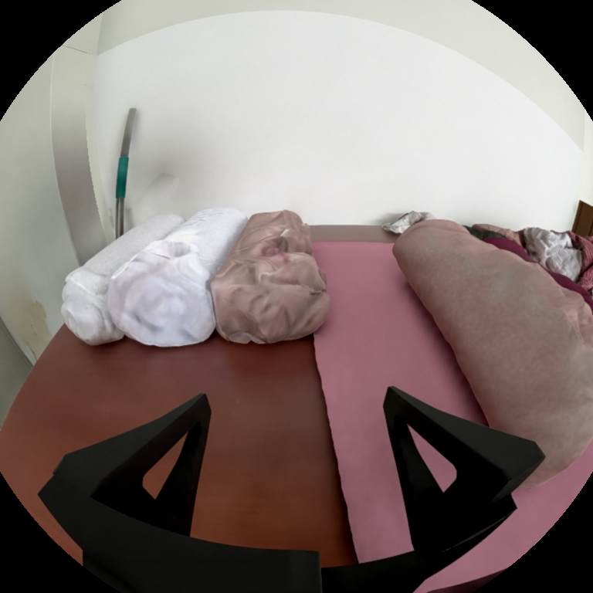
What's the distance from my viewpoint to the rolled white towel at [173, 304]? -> About 22 centimeters.
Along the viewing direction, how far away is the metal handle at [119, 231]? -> About 44 centimeters.
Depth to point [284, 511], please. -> About 11 centimeters.
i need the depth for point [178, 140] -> About 44 centimeters.
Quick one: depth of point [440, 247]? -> About 24 centimeters.
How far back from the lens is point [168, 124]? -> About 41 centimeters.
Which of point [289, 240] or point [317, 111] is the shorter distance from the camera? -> Point [289, 240].
